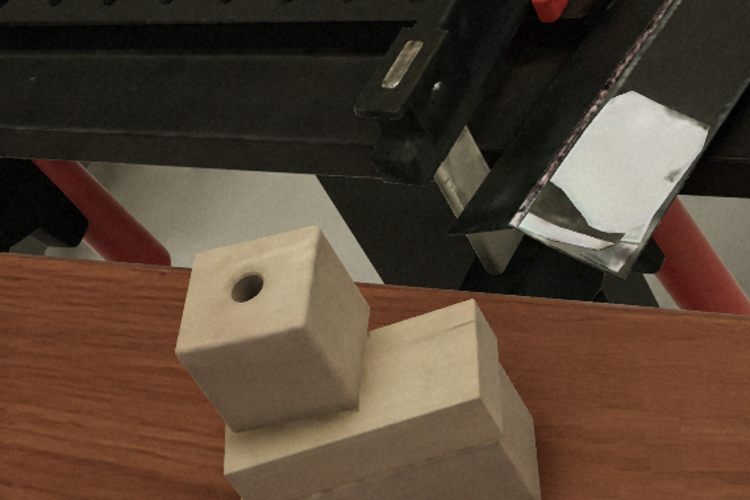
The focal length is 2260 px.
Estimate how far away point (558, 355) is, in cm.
53.3
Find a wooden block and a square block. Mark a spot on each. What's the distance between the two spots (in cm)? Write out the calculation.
Wooden block: at (455, 361), depth: about 48.2 cm
Square block: at (241, 351), depth: about 47.3 cm
Offset in the image plane: about 4.5 cm
Depth offset = 48.2 - 47.3 = 0.9 cm
Total distance = sqrt(offset in the image plane^2 + depth offset^2) = sqrt(4.5^2 + 0.9^2) = 4.6 cm
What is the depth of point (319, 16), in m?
0.720
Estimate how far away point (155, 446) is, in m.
0.568
